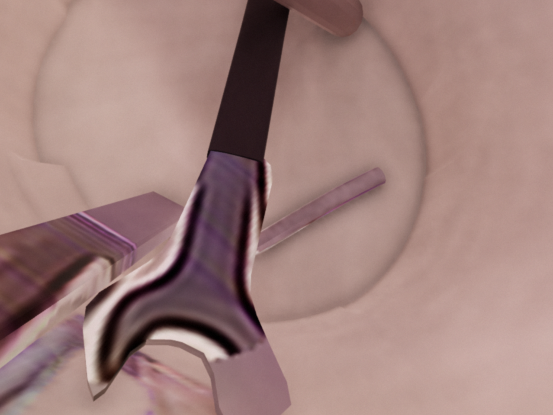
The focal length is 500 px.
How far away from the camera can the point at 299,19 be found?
316 millimetres

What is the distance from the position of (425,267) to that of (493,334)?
0.09 metres

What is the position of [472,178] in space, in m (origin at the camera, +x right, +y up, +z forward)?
(0.093, 0.014, 0.239)

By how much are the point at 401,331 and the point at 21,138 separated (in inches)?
8.61

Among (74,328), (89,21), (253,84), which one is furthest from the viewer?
(89,21)

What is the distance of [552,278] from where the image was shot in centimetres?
14.6

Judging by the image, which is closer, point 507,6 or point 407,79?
point 507,6

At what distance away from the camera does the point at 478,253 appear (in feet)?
0.65

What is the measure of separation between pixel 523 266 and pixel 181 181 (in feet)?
0.62

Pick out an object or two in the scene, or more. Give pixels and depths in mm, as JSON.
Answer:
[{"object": "open end wrench", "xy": [186, 291], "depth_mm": 132}, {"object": "long thin rod", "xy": [333, 202], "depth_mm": 285}]

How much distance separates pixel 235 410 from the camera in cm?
11.1

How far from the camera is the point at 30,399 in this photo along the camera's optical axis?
10.2 cm

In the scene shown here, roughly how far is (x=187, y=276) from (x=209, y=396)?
1.26 inches

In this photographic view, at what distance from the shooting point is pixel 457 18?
9.76 inches

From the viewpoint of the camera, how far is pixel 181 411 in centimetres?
11.9

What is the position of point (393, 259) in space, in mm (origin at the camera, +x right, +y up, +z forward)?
(68, -30, 296)

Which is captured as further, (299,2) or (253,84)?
(299,2)

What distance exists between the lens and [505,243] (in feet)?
0.60
